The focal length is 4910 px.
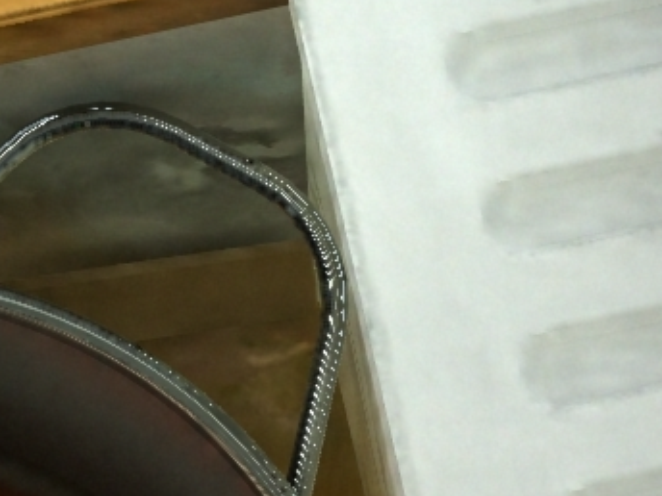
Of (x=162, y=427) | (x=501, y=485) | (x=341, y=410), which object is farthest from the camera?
(x=341, y=410)

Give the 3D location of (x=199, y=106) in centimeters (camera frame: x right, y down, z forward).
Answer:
(-1.6, -1.7, 59.4)

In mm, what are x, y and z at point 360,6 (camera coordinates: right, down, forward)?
(3, -27, 556)

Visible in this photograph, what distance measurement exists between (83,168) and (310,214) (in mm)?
37

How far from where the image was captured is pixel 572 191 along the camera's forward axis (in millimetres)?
550

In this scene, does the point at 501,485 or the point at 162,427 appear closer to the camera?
the point at 501,485

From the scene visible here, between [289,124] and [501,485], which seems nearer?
[501,485]

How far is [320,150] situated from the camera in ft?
1.908

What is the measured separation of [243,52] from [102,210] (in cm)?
4.8

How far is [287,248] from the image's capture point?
2.093 ft

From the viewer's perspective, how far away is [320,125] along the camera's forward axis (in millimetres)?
554

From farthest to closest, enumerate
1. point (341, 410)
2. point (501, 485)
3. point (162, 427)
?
point (341, 410) > point (162, 427) > point (501, 485)

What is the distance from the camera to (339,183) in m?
0.549

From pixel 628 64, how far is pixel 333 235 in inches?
2.06

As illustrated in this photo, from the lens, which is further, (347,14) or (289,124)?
(289,124)

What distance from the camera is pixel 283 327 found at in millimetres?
646

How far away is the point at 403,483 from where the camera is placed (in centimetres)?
53.7

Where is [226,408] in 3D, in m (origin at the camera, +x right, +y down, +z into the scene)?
(-0.014, 0.021, 0.641)

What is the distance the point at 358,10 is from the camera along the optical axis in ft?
1.823

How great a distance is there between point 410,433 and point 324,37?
1.88 inches

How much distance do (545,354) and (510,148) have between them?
0.94 inches

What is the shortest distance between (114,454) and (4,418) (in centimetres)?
1.6

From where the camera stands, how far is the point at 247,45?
22.77 inches
